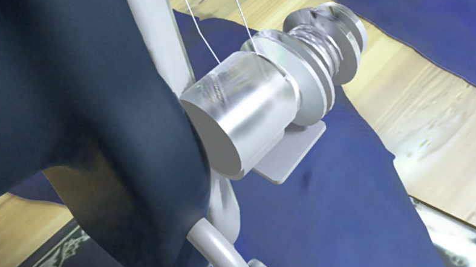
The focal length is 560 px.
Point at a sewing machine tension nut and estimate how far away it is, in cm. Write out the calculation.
Position in the image: (335, 25)
Edge pixels: (304, 7), (359, 65)
Size in pixels = sqrt((359 - 304)^2 + (65 - 7)^2) = 80 px
Real size ≈ 1.9 cm
Depth = focal length * real size / size in pixels = 560 * 1.9 / 80 = 13.3 cm
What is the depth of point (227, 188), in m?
0.146
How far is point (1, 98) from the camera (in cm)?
9.0
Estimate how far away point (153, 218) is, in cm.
10.6
